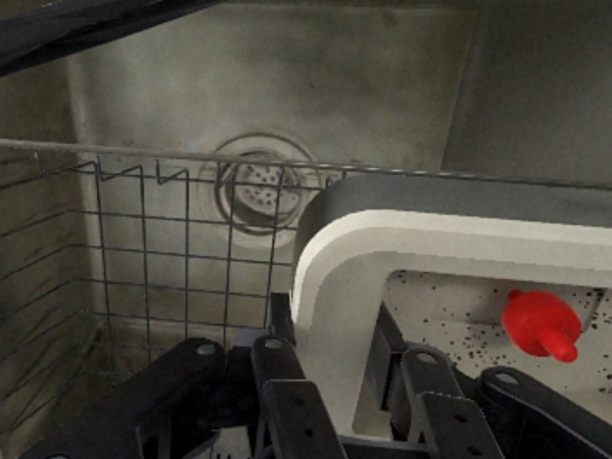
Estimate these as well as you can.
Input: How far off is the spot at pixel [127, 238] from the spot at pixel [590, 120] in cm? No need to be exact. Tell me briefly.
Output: Straight-line distance, the spot at pixel [590, 120] to the spot at pixel [127, 238]: 35 centimetres.
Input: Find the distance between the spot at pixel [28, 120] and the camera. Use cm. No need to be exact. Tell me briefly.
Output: From where the picture was taken, the spot at pixel [28, 120] is about 28 centimetres away.
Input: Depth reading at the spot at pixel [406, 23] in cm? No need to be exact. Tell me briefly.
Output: Seen from the camera, the spot at pixel [406, 23] lies at a depth of 34 centimetres.
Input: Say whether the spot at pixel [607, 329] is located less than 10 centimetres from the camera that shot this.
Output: no
